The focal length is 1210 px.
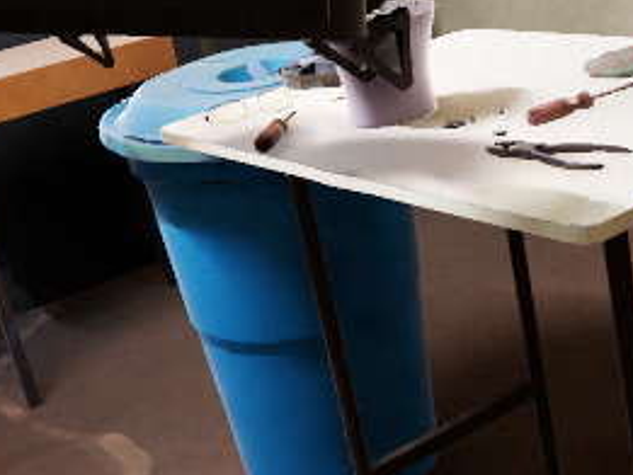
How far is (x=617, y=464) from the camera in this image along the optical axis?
2.25 metres

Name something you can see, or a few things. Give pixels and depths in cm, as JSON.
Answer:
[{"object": "brown handled screwdriver", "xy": [559, 110], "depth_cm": 142.4}, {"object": "crumpled striped cloth", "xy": [612, 69], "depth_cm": 156.5}, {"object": "grey pliers", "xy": [525, 151], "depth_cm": 130.2}]

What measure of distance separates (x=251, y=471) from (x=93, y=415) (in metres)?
0.74

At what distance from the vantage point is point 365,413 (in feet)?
7.20

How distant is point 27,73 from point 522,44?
4.701 ft

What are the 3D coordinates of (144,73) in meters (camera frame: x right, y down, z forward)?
(-0.425, -0.407, 3.065)

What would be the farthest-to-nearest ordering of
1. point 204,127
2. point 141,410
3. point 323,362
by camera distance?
point 141,410 > point 323,362 > point 204,127

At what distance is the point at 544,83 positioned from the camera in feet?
5.31

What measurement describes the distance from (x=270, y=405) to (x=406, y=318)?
289 millimetres

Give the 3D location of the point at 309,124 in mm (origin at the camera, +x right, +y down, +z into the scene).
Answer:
(-10, -154, 1664)

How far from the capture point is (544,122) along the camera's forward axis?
142.2cm

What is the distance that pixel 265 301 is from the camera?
2.09 metres

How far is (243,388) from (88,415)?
2.861 feet

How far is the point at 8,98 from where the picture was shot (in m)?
2.90

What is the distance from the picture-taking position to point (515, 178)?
125.5cm

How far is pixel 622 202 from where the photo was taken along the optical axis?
1.12m

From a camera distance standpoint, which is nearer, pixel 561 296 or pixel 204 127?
pixel 204 127
